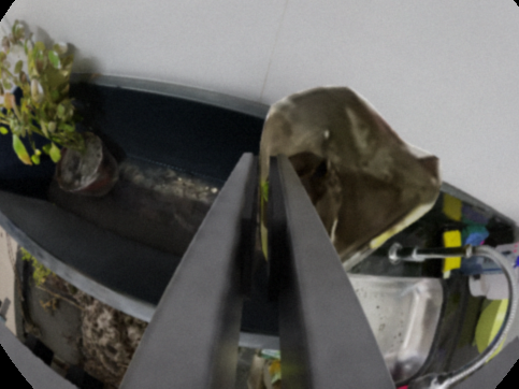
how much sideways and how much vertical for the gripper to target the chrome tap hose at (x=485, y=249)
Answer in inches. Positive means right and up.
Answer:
[13, -5]
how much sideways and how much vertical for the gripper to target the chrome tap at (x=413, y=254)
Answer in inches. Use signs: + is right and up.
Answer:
[12, -9]
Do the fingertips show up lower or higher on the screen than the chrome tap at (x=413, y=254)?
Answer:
higher
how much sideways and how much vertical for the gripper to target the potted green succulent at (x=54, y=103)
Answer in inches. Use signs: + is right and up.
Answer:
[-10, 3]
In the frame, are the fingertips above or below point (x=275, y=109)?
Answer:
below
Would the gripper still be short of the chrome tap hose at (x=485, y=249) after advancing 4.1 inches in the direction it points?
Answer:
no
